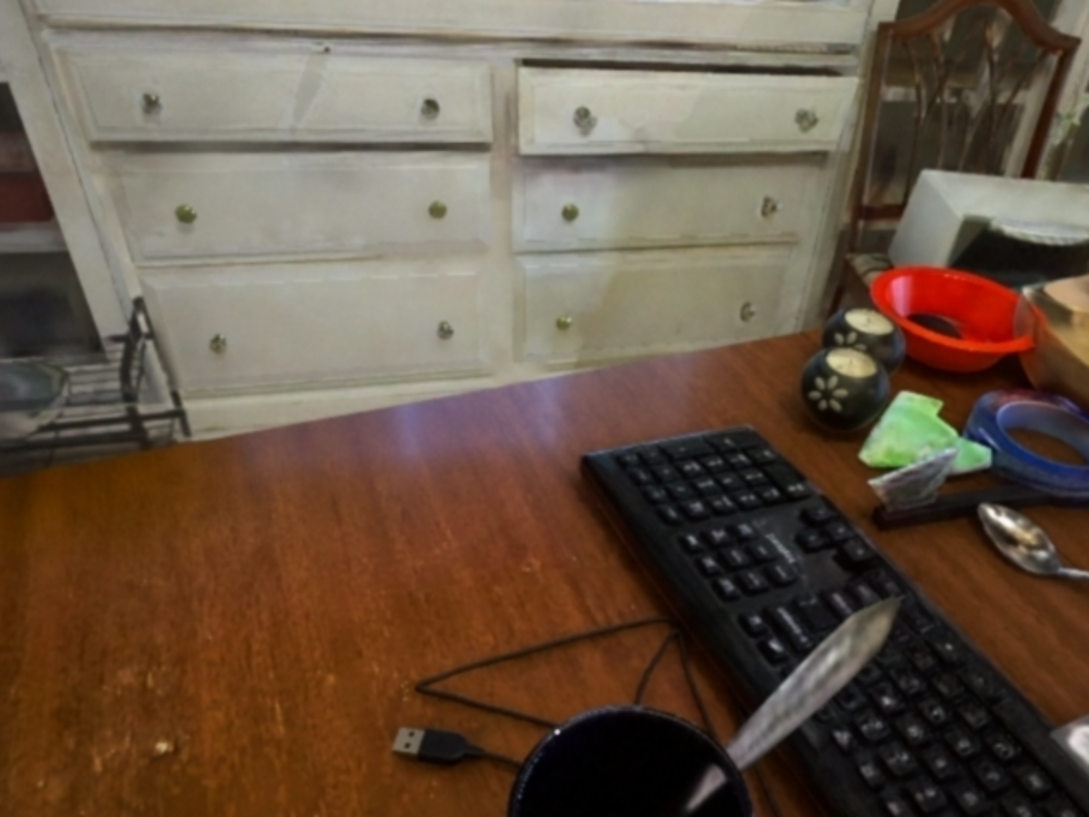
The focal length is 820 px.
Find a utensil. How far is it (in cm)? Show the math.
Location: (830, 678)
Endpoints: (735, 762), (897, 600)
Apparent size = √((897 − 735)² + (762 − 600)²) = 229 px
True size ≈ 8.1 cm
Depth = focal length × true size ÷ apparent size = 820 × 8.1 ÷ 229 = 29.0 cm
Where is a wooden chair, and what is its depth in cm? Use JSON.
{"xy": [894, 31], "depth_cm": 154.7}
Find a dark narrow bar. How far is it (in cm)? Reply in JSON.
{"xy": [916, 491], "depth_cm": 52.8}
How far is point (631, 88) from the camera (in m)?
1.483
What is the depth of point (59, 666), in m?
0.401
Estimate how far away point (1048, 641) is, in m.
0.475
